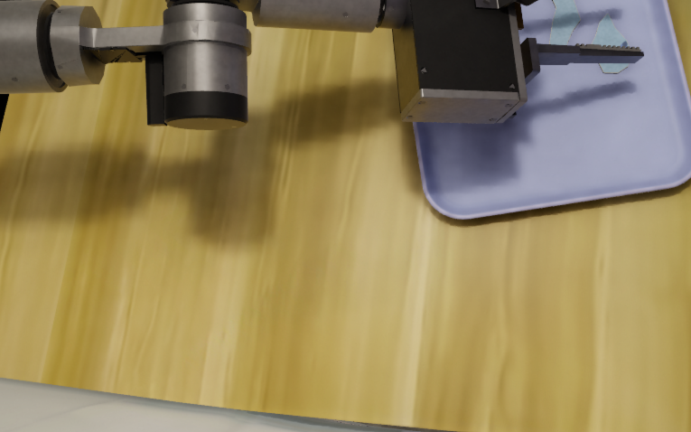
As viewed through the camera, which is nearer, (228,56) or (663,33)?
(228,56)

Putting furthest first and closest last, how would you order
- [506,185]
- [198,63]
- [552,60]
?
[506,185], [552,60], [198,63]

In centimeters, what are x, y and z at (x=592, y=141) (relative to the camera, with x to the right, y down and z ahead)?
(19.2, -5.8, 64.3)

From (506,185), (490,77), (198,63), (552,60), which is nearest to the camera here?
(198,63)

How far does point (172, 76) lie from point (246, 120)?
0.176 feet

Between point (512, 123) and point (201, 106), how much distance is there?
26.3 centimetres

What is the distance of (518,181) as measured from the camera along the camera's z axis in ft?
2.11

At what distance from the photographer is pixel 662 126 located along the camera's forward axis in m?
0.64

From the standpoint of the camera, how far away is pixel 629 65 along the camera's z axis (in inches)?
25.76

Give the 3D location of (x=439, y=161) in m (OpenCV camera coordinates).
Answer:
(0.075, -0.043, 0.655)

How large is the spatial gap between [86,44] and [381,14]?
203 mm

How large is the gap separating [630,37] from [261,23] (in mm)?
305

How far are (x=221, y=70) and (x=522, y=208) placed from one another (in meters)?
0.25

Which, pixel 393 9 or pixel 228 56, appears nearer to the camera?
pixel 228 56

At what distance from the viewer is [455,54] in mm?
553

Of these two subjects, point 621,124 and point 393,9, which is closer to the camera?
point 393,9

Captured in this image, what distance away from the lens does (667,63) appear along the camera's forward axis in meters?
0.65

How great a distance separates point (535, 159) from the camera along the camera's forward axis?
2.117 feet

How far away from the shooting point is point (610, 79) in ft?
2.15

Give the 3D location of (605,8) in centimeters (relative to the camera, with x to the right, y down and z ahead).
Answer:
(21.1, -16.8, 66.9)

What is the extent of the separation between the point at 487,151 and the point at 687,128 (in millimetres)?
152

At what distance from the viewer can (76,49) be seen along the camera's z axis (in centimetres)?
52.2

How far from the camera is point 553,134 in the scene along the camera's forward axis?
648 millimetres
